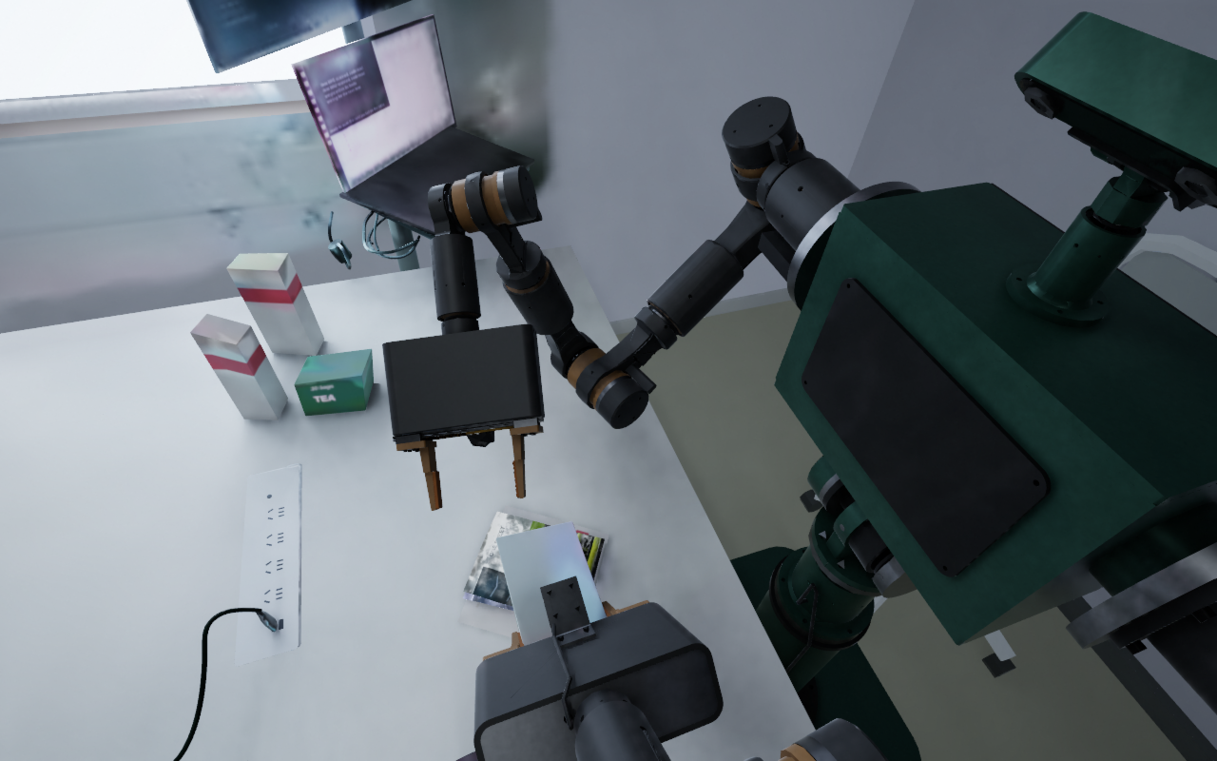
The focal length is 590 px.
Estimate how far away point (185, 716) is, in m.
0.669
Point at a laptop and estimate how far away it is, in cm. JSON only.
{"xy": [378, 79], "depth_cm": 115.1}
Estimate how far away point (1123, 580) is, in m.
0.401
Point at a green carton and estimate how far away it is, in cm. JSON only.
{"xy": [332, 372], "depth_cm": 92.5}
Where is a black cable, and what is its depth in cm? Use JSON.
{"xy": [267, 617], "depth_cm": 71.6}
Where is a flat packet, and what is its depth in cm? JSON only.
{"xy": [503, 620], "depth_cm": 75.5}
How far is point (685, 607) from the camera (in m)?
0.783
